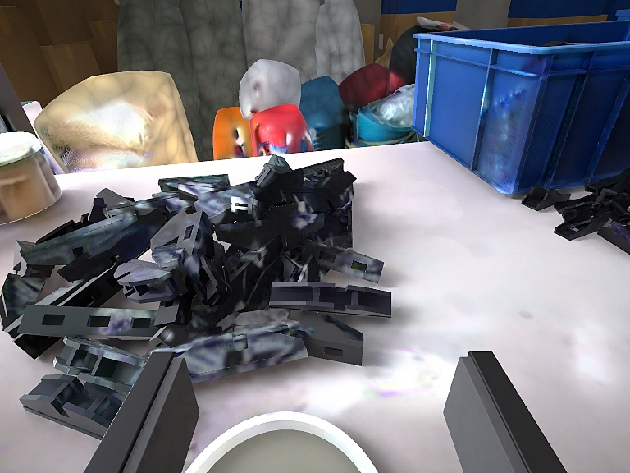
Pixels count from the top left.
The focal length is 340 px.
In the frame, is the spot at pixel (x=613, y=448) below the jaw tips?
Yes.
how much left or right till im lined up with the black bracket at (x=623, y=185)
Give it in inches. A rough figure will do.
Right: 10 inches.
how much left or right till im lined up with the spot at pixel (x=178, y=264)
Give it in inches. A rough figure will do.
Left: 3 inches.
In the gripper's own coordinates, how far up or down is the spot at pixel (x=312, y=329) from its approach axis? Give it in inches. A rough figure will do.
Down: 2 inches.
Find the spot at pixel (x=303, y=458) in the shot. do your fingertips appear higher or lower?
Higher.
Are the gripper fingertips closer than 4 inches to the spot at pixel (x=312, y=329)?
Yes.
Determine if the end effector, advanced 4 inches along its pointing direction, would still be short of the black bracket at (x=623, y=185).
Yes.
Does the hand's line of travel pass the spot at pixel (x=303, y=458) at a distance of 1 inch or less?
No.
